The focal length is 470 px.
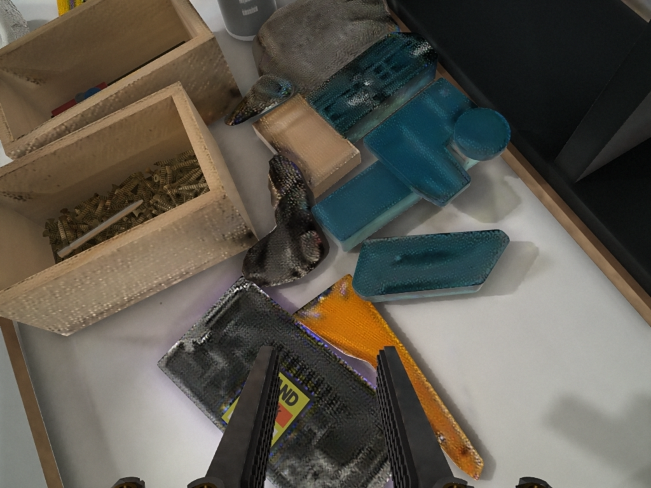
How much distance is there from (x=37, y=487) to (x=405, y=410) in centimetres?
27.8

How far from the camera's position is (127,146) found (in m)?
0.354

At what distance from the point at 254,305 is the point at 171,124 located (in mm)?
150

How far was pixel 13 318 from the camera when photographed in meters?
0.311

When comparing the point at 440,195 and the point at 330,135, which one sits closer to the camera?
the point at 440,195

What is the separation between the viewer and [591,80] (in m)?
0.346

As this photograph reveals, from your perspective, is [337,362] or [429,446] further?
[337,362]

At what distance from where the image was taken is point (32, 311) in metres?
0.314

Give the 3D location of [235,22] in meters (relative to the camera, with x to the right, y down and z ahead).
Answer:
(-0.081, -0.200, 0.426)

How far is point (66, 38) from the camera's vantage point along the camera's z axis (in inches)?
15.09

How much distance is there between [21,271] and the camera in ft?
1.089

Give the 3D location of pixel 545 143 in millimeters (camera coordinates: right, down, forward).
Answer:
(155, -71, 333)

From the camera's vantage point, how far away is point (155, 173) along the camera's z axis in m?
0.379

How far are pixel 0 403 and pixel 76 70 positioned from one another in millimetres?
274

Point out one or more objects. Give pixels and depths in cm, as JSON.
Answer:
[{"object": "small wooden block", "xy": [302, 135], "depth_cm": 38.0}, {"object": "teal block", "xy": [447, 268], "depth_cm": 31.7}]

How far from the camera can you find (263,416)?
14.7 cm

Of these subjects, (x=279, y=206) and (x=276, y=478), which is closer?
(x=276, y=478)

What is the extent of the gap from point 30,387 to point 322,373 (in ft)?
0.688
